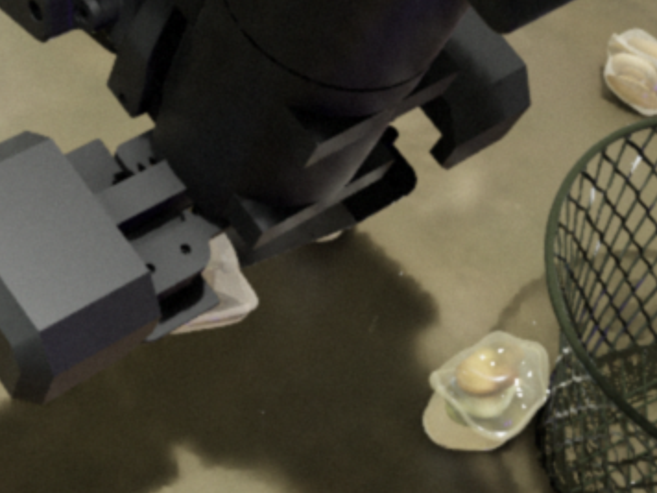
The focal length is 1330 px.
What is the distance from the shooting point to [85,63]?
24.91 inches

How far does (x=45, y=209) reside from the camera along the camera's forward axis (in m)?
0.324

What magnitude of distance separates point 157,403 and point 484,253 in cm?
16.4

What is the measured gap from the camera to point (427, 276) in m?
0.563

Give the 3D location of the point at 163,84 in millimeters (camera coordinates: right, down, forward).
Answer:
(-43, -42, 347)

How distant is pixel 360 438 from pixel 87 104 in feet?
0.714

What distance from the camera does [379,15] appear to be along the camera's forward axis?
28.0 centimetres

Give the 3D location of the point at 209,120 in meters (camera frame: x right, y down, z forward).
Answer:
(-0.029, -0.031, 0.326)

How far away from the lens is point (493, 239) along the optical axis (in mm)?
585

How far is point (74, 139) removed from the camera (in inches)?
23.38

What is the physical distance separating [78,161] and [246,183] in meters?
0.061

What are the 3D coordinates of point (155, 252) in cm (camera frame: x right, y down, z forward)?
(-4.5, 0.1, 34.4)

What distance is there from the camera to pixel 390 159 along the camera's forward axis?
36.4cm

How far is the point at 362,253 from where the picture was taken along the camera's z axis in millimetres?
567

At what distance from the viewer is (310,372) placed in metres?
0.517
